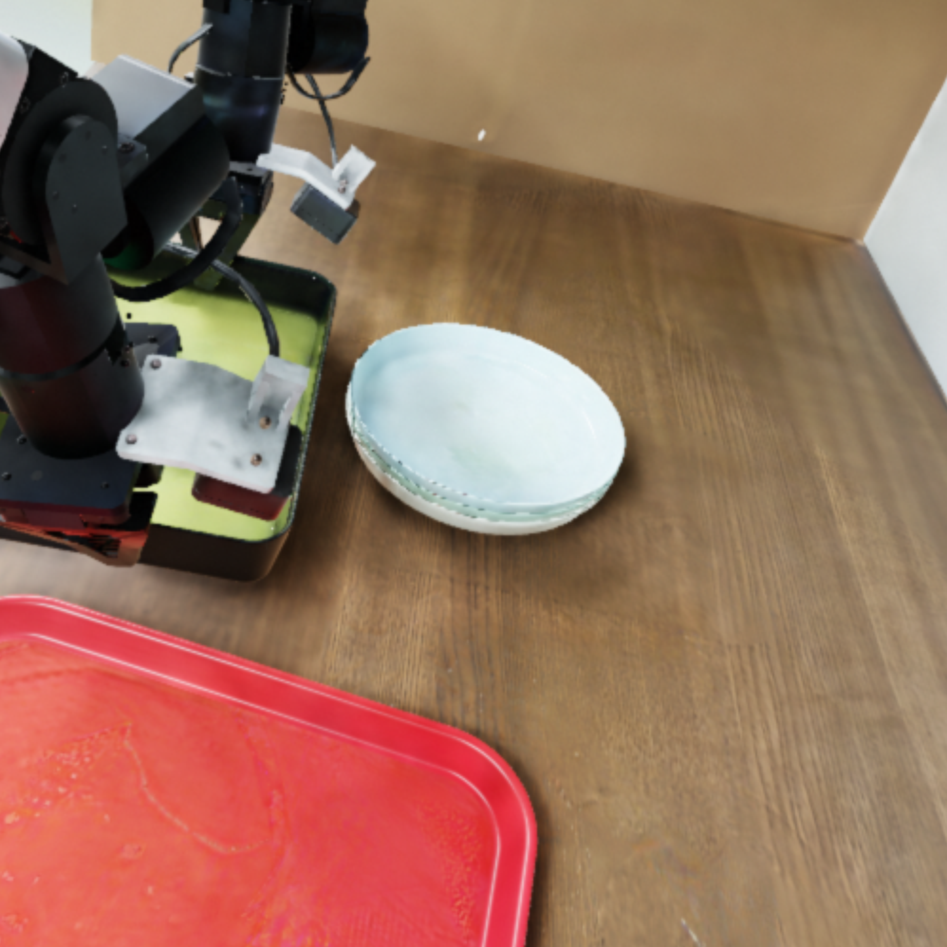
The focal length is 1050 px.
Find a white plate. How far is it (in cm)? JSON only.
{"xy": [492, 524], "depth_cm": 62.3}
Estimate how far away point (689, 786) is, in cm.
53.5
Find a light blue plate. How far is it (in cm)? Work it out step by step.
Position in the image: (426, 401)
Endpoints: (351, 374), (620, 463)
Span in pixels = sqrt((620 - 351)**2 + (463 - 374)**2) = 283 px
Real span ~ 18.6 cm
Depth = focal length * real span / span in pixels = 1050 * 18.6 / 283 = 69.0 cm
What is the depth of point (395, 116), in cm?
106.3
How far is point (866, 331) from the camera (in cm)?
94.9
